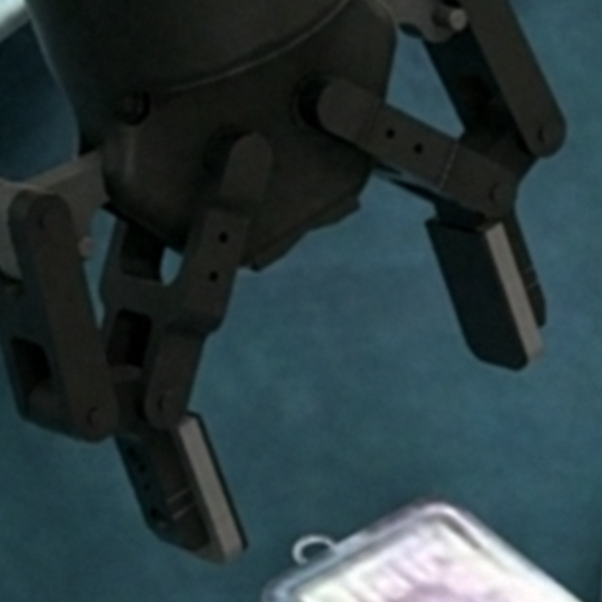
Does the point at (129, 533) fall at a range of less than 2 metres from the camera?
yes
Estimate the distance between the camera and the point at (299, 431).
1.46 metres
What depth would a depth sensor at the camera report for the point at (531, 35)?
1.58 metres
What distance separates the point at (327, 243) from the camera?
1.51 metres
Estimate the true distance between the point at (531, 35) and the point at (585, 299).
0.11 metres
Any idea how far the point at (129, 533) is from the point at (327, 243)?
0.12 metres
